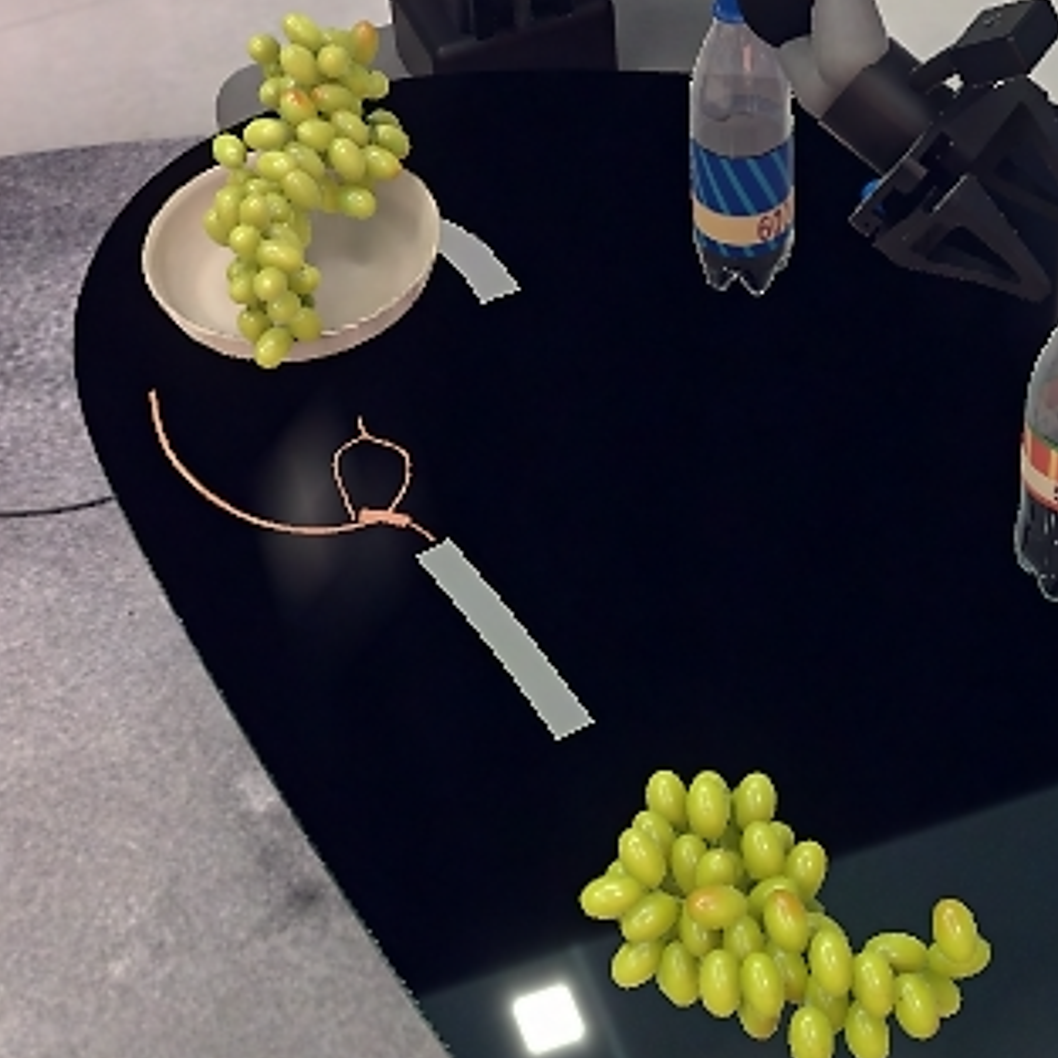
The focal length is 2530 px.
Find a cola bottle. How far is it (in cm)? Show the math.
Position in the image: (725, 89)
Opposite edges: (690, 135), (790, 132)
Apparent size = sqrt((790 - 690)^2 + (135 - 132)^2) = 100 px
Real size: about 6.2 cm
Depth = focal length * real size / apparent size = 2530 * 6.2 / 100 = 156.9 cm
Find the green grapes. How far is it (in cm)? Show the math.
Position in the image: (691, 880)
Opposite edges: (622, 836), (929, 1033)
Apparent size = sqrt((929 - 622)^2 + (1033 - 836)^2) = 365 px
Real size: about 17.2 cm
Depth = focal length * real size / apparent size = 2530 * 17.2 / 365 = 119.2 cm
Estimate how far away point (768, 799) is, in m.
1.26
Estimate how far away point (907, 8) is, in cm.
247.5
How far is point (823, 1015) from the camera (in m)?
1.19
